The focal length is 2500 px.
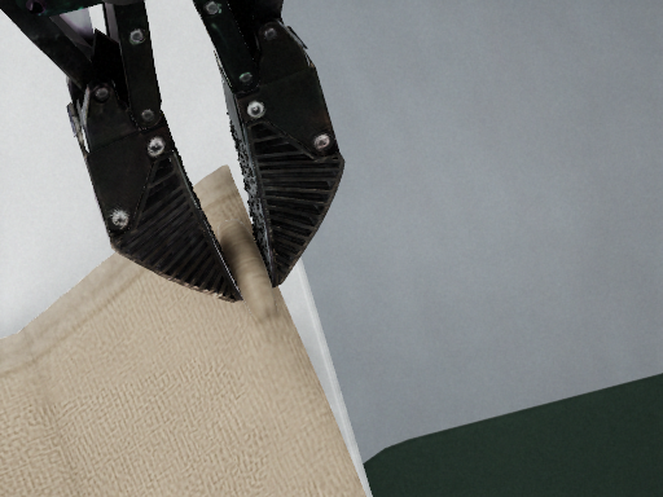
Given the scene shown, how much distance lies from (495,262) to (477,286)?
0.023 metres

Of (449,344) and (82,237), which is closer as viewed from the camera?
(82,237)

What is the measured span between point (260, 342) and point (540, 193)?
1.019 metres

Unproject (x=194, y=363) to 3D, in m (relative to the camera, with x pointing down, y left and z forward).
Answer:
(0.036, 0.043, 0.785)

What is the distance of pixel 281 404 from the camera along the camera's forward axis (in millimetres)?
760

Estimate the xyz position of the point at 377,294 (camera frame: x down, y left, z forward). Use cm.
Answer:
(3.2, -3.2, 173.1)

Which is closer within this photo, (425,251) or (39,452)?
(39,452)

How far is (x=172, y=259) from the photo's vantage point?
2.403ft

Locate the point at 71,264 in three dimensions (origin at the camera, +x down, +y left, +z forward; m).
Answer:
(0.006, 0.090, 0.866)

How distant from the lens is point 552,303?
1720 millimetres

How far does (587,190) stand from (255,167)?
3.469 ft

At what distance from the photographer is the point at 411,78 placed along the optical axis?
1808 millimetres

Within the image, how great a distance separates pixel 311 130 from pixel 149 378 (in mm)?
121

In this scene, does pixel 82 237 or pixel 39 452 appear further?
pixel 82 237

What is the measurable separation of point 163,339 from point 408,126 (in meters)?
1.006

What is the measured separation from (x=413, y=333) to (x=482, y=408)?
0.073 metres

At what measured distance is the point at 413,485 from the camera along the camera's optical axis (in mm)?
1318

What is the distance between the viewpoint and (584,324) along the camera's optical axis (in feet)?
5.615

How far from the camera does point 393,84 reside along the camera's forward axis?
1.806 m

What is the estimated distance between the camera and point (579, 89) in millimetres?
1795

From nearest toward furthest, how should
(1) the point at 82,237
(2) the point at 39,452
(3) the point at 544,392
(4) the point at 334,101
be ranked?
(2) the point at 39,452
(1) the point at 82,237
(3) the point at 544,392
(4) the point at 334,101

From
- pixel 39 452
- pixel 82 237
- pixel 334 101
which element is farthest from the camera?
pixel 334 101

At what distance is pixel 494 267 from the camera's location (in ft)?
5.692
